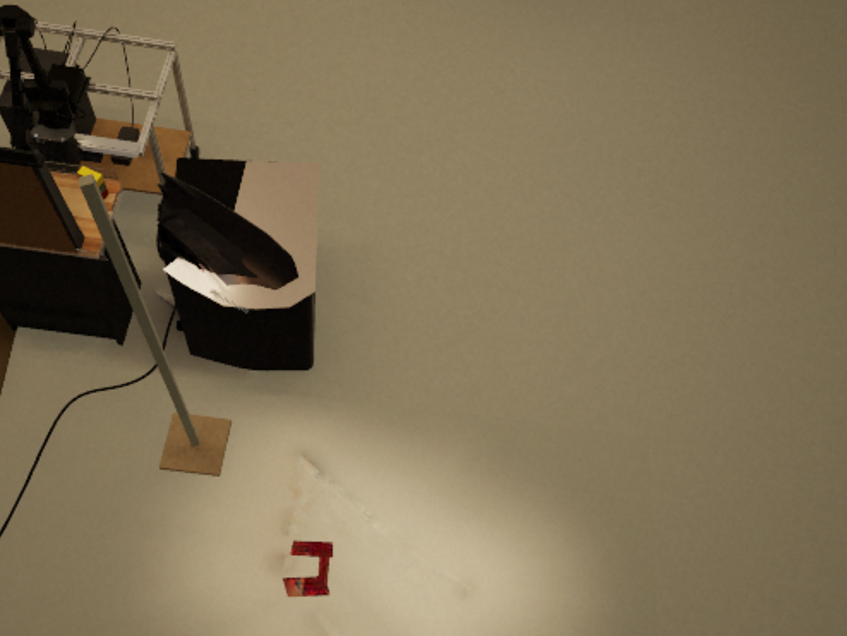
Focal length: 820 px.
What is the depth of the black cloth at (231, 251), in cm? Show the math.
Physical span ~ 41.1 cm
Edge pixels: (157, 215), (291, 281)
Span in the image = sqrt((291 - 157)**2 + (281 - 215)**2) = 149 px
Distance from the camera = focal length * physical span / span in the image = 820 * 41.1 / 149 = 226.2 cm
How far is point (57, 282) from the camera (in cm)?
230.2
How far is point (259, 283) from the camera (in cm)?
221.6
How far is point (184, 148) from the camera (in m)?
2.810
